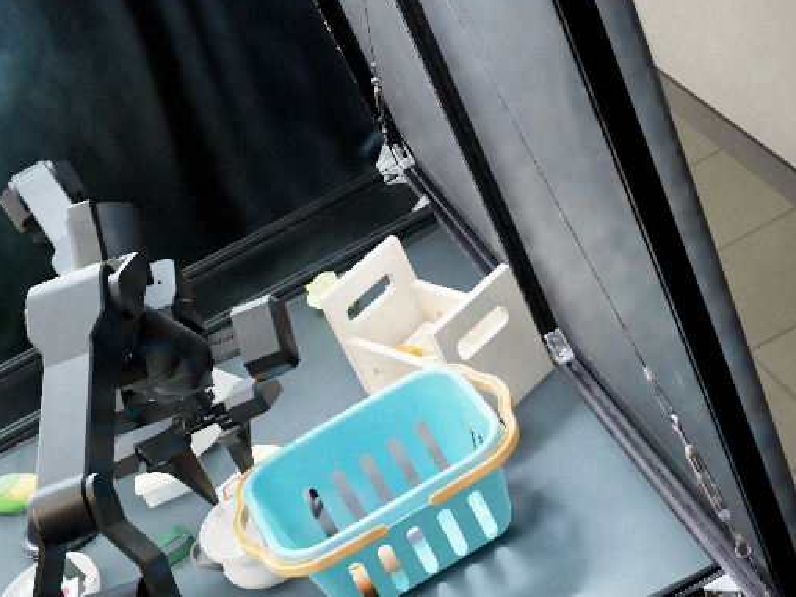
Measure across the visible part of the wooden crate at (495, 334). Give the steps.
True size ~ 23.9 cm
Edges: (323, 310), (535, 326)
Size in pixels = sqrt((535 - 323)**2 + (326 - 310)**2) = 213 px
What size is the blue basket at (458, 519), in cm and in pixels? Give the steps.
True size ~ 26.5 cm
Edges: (267, 565), (513, 417)
Size in pixels = sqrt((513 - 267)**2 + (565 - 417)**2) = 287 px
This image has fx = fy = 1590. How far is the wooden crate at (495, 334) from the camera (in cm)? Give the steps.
Depth = focal length * true size / size in pixels = 1590 * 23.9 / 213 = 178.4 cm
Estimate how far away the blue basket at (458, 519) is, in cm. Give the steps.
Depth = focal length * true size / size in pixels = 1590 * 26.5 / 287 = 146.8 cm
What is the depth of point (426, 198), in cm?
208.7
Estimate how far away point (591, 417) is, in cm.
164.6
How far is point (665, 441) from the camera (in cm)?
148.7
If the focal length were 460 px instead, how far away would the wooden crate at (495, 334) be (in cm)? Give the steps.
Depth = focal length * true size / size in pixels = 460 * 23.9 / 213 = 51.6 cm
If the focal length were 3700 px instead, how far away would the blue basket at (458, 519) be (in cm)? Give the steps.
Depth = focal length * true size / size in pixels = 3700 * 26.5 / 287 = 341.6 cm
